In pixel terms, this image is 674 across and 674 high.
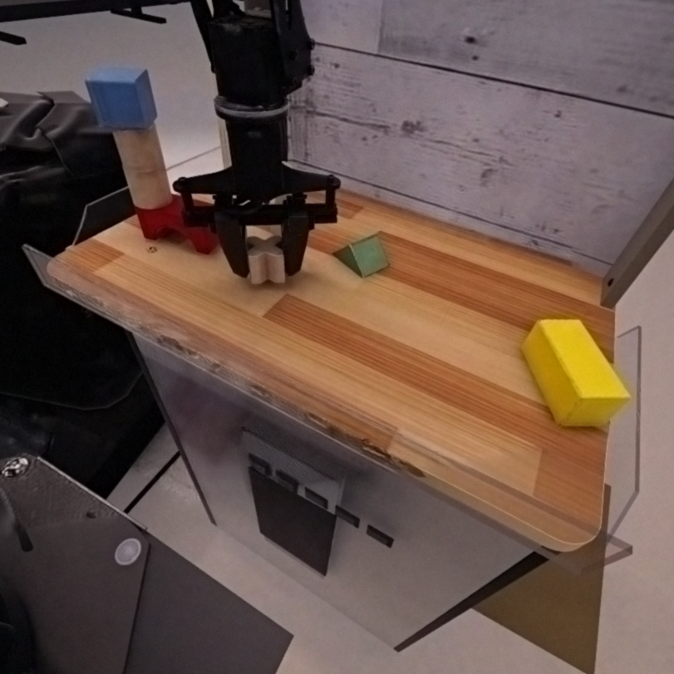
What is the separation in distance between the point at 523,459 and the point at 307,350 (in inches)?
5.47

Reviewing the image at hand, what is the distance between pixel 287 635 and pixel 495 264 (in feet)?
0.986

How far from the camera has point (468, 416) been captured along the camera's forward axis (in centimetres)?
23.0

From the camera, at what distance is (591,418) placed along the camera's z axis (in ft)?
0.733

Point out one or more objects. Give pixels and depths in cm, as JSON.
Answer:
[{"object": "plain wooden cross-shaped block", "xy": [261, 260], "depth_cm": 27.5}, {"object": "dark grey panel", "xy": [308, 492], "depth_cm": 32.1}, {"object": "blue block", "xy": [130, 97], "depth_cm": 24.5}, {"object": "yellow rectangular block", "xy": [597, 386], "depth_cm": 21.4}, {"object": "green block", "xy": [371, 249], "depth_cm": 31.5}, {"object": "plain wooden cylinder", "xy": [159, 196], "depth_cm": 29.9}]

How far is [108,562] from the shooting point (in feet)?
0.481

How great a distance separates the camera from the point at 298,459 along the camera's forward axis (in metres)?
0.291

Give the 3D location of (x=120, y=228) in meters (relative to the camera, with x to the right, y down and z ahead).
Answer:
(-0.185, -0.094, 0.338)

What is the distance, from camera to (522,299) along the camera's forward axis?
0.306 m

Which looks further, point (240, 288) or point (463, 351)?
point (240, 288)

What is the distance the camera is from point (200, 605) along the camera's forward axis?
0.142m

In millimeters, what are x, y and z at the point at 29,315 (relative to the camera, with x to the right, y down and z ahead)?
(-329, -23, 424)

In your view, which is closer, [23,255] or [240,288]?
[240,288]

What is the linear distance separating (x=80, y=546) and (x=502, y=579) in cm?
25.9

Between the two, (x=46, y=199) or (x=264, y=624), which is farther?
(x=46, y=199)

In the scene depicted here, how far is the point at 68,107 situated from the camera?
49.4 centimetres

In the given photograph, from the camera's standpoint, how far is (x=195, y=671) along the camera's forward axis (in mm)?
130

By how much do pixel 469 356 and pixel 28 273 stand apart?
44.2cm
